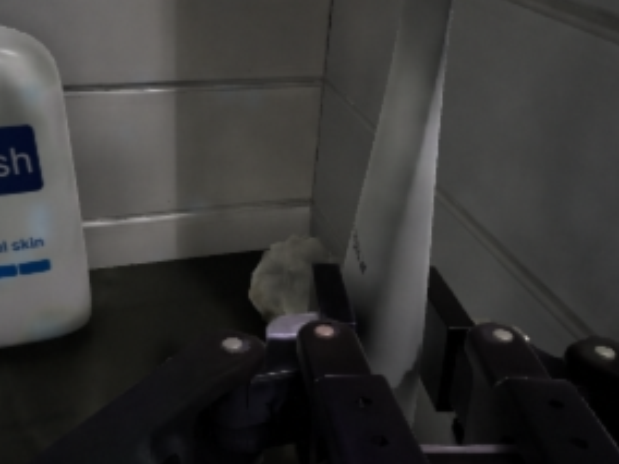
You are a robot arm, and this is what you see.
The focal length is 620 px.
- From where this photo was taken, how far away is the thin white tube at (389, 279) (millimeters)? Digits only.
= 130
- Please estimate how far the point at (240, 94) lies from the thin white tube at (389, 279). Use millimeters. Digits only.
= 217
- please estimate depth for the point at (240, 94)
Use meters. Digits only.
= 0.324
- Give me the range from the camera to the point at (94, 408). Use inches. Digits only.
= 10.5
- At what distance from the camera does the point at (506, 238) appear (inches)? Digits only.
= 7.8
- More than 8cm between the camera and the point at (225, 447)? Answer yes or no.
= yes
